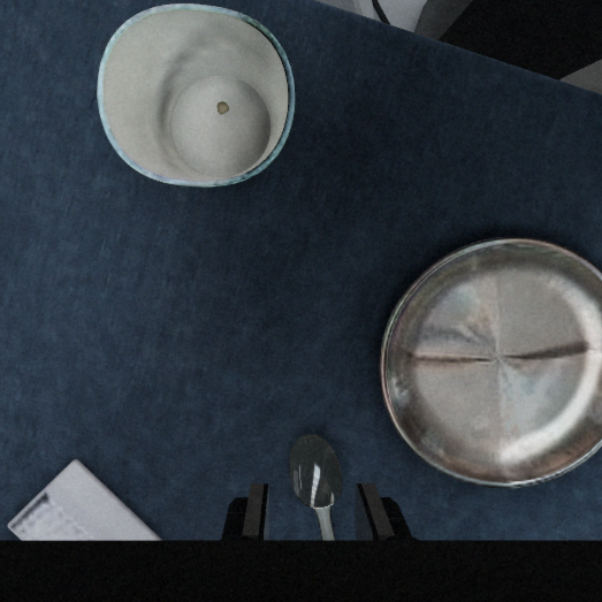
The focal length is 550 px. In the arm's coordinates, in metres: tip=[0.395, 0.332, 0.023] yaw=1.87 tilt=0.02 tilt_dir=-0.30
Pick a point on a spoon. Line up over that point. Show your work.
Spoon: at (304, 472)
Spot straight below the gripper: (304, 405)
Error right in the picture ≈ 0.000 m
Error up in the picture ≈ -0.039 m
Picture right, in the arm's axes = (cos(yaw), sin(yaw)) = (cos(1.87), sin(1.87)) = (-0.295, 0.956)
Picture up, in the arm's axes = (-sin(yaw), cos(yaw)) = (-0.956, -0.295)
Move = error right × picture right + error up × picture up = 0.000 × (-0.295, 0.956) + (-0.039) × (-0.956, -0.295) = (0.037, 0.012) m
New position = tip + move = (0.395, 0.332) + (0.037, 0.012) = (0.432, 0.344) m
Length of the move = √(0.037² + 0.012²) = 0.039 m
Lined up before the move (within 0.02 m)? 0.039 ≥ 0.02, so no
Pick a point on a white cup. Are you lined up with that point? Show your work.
White cup: at (238, 58)
Spot straight below the gripper: (304, 405)
Error right in the picture ≈ -0.032 m
Error up in the picture ≈ 0.181 m
Picture right, in the arm's axes = (cos(yaw), sin(yaw)) = (cos(1.87), sin(1.87)) = (-0.295, 0.956)
Picture up, in the arm's axes = (-sin(yaw), cos(yaw)) = (-0.956, -0.295)
Move = error right × picture right + error up × picture up = -0.032 × (-0.295, 0.956) + 0.181 × (-0.956, -0.295) = (-0.164, -0.084) m
New position = tip + move = (0.395, 0.332) + (-0.164, -0.084) = (0.231, 0.248) m
Length of the move = √((-0.164)² + (-0.084)²) = 0.184 m
Lined up (within 0.02 m)? 0.184 ≥ 0.02, so no
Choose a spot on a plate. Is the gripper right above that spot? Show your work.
Plate: at (549, 389)
Spot straight below the gripper: (304, 405)
Error right in the picture ≈ 0.139 m
Error up in the picture ≈ 0.010 m
Picture right, in the arm's axes = (cos(yaw), sin(yaw)) = (cos(1.87), sin(1.87)) = (-0.295, 0.956)
Picture up, in the arm's axes = (-sin(yaw), cos(yaw)) = (-0.956, -0.295)
Move = error right × picture right + error up × picture up = 0.139 × (-0.295, 0.956) + 0.010 × (-0.956, -0.295) = (-0.051, 0.130) m
New position = tip + move = (0.395, 0.332) + (-0.051, 0.130) = (0.344, 0.462) m
Length of the move = √((-0.051)² + 0.130²) = 0.140 m
Lined up (within 0.02 m)? 0.140 ≥ 0.02, so no
